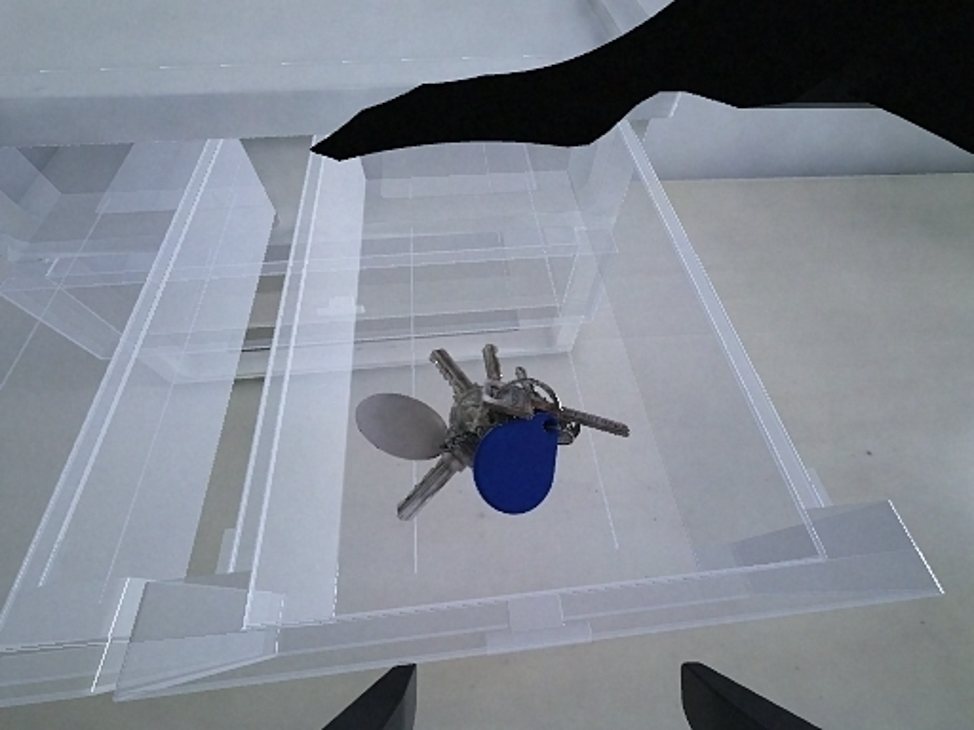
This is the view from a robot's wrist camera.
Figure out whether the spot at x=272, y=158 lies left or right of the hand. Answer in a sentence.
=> To line up with the spot at x=272, y=158, the gripper must shift left.
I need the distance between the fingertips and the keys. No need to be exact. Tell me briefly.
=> Distance from the fingertips to the keys: 9 centimetres.
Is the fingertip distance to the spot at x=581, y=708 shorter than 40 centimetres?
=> Yep
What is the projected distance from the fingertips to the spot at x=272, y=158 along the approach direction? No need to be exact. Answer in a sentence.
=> The forward distance from the fingertips along the gripper's pointing direction to the spot at x=272, y=158 is 9 centimetres.
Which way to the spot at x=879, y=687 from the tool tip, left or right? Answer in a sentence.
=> To center on the spot at x=879, y=687, the arm must translate right.
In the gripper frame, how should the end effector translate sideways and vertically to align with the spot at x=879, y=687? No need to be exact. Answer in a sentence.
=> The in-plane displacement from the gripper axis to the spot at x=879, y=687 amounts to 23 centimetres right and 11 centimetres down.
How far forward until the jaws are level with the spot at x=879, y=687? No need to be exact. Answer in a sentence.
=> In the pointing direction, the distance still to close between the jaws and the spot at x=879, y=687 is 17 centimetres.
